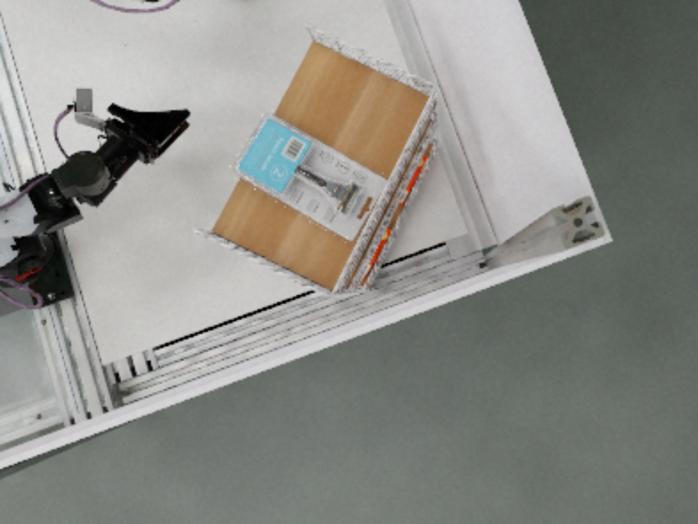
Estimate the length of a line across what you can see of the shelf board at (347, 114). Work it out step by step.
Actual size ≈ 11.7 cm
Edges: (333, 143), (371, 67)
Size in the image = √((371 − 333)² + (143 − 67)²) = 85 px
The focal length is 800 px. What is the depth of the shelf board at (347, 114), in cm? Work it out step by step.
Distance = focal length × actual size ÷ size in the image = 800 × 11.7 ÷ 85 = 110.1 cm
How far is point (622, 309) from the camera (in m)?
2.214
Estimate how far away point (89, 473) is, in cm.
213.0
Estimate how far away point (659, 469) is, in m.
2.149
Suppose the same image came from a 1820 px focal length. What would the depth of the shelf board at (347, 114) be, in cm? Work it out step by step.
Distance = focal length × actual size ÷ size in the image = 1820 × 11.7 ÷ 85 = 250.5 cm
